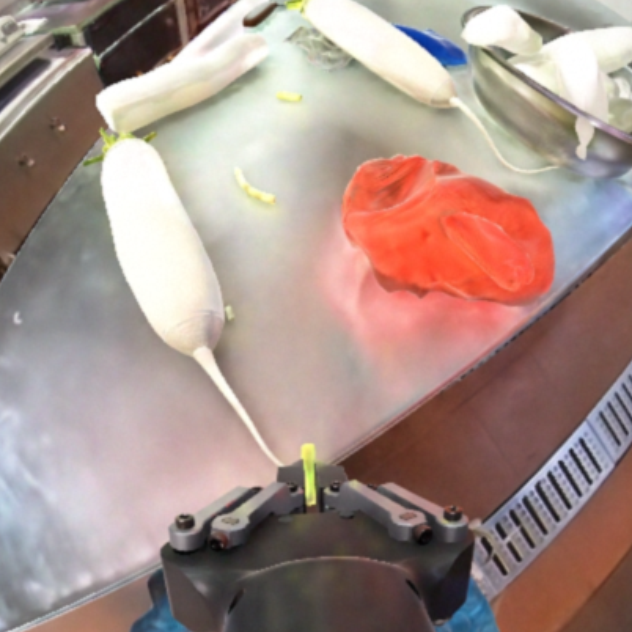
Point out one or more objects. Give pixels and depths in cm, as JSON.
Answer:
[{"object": "steel bowl", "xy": [609, 148], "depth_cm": 35.3}, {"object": "peeled white radish", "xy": [238, 52], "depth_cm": 43.9}]

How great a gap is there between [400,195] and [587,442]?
1.220 meters

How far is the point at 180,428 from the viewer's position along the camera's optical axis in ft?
0.923

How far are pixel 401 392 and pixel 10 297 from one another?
1.184 ft

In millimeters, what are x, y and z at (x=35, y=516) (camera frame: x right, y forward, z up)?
(-210, 239, -149)

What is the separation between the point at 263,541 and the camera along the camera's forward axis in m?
0.109

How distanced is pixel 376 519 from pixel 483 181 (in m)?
0.228

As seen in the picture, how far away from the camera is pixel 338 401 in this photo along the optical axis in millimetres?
298

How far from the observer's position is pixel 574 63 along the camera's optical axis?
300 millimetres

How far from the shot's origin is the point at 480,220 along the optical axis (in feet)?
0.733

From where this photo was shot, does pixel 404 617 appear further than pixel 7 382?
No

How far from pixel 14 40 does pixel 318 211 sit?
1392 millimetres

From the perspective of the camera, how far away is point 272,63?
0.505 metres

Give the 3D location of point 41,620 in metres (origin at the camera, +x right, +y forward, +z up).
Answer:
(-0.201, 0.202, -0.224)

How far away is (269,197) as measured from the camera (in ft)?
1.227

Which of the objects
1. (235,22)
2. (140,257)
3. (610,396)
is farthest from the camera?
(610,396)

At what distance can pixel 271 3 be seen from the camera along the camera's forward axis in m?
0.583

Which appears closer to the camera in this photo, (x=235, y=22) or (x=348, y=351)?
(x=348, y=351)
